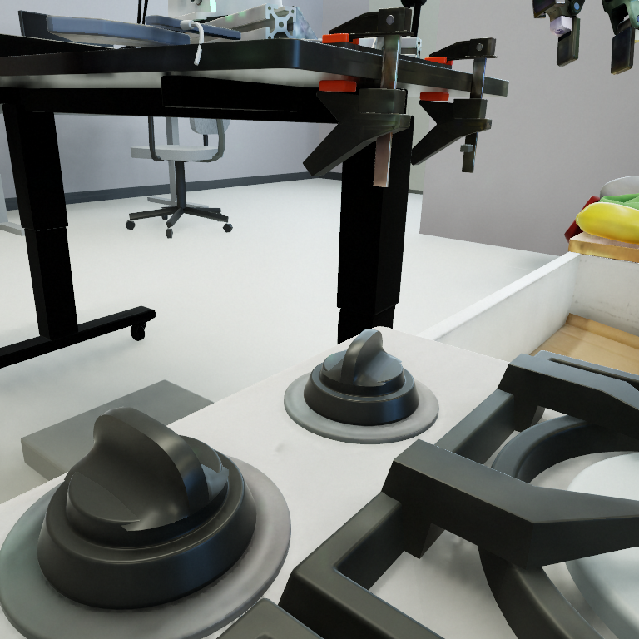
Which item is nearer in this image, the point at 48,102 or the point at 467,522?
the point at 467,522

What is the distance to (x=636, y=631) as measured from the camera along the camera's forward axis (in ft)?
0.31

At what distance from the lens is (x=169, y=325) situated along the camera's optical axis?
1.85 m

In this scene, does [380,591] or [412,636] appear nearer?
[412,636]

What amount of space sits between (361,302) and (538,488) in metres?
0.73

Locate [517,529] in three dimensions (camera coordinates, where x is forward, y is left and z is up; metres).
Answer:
(0.100, -0.036, -0.038)

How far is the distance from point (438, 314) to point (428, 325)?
0.13m

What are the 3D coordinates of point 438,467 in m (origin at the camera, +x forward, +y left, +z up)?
(0.113, -0.024, -0.030)

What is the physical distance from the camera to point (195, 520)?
10.7 centimetres

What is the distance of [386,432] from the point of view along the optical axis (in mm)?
159

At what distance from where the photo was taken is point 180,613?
9.9 centimetres

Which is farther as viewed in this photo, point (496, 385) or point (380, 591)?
point (496, 385)

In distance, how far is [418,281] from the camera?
243.4 cm

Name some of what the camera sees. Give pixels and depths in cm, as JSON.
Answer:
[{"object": "yellow banana", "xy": [613, 216], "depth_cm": 50.1}, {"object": "stove knob", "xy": [187, 514], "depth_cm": 10.4}]

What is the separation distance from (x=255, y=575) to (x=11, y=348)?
4.887ft

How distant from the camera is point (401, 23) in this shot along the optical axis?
581 millimetres

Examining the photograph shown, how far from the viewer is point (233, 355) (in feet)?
5.35

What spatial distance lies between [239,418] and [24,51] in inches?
44.61
